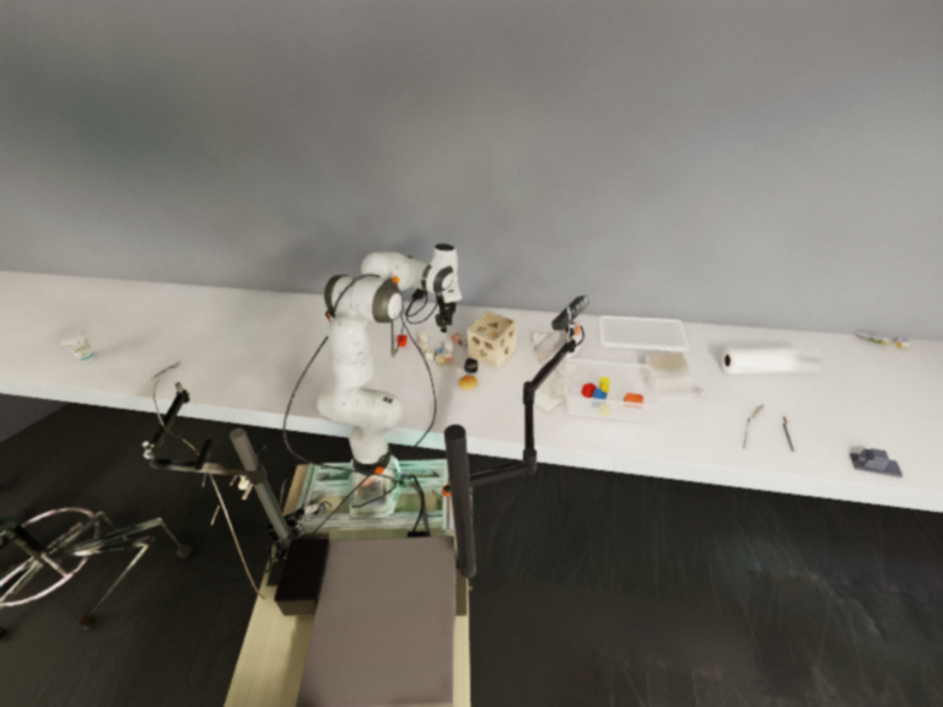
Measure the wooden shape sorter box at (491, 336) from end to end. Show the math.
True size ≈ 19.6 cm
Opposite edges: (482, 362), (499, 315)
Apparent size = √((499 − 482)² + (362 − 315)²) = 50 px
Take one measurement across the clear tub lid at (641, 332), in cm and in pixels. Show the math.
True size ≈ 34.2 cm
Opposite edges: (600, 330), (686, 336)
Apparent size = √((686 − 600)² + (336 − 330)²) = 86 px
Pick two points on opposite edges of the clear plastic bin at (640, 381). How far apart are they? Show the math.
True size ≈ 31.0 cm
Opposite edges: (565, 386), (656, 394)
Apparent size = √((656 − 565)² + (394 − 386)²) = 91 px
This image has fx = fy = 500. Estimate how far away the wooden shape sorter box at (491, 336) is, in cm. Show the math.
Depth = focal length × true size / apparent size = 500 × 19.6 / 50 = 196.0 cm
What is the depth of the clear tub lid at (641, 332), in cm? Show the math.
Depth = focal length × true size / apparent size = 500 × 34.2 / 86 = 198.8 cm
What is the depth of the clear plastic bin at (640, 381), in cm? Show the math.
Depth = focal length × true size / apparent size = 500 × 31.0 / 91 = 170.3 cm
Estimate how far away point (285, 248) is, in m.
2.260
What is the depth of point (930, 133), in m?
1.525
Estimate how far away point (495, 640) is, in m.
2.167
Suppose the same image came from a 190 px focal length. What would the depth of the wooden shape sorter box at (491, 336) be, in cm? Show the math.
Depth = focal length × true size / apparent size = 190 × 19.6 / 50 = 74.5 cm
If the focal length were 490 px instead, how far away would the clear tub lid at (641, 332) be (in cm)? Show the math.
Depth = focal length × true size / apparent size = 490 × 34.2 / 86 = 194.9 cm
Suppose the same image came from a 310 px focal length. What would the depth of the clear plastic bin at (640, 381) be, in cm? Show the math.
Depth = focal length × true size / apparent size = 310 × 31.0 / 91 = 105.6 cm
